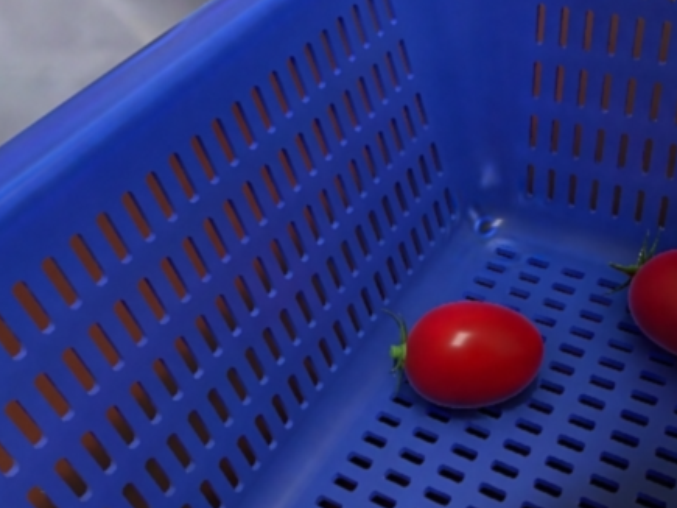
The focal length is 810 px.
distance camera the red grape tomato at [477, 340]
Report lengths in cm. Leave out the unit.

20.6

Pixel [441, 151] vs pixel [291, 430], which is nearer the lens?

pixel [291, 430]

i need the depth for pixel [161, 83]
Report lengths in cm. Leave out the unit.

17.4

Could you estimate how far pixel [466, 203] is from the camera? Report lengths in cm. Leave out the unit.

27.2

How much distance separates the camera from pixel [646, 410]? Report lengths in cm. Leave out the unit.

21.2

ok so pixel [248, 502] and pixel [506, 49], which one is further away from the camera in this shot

pixel [506, 49]

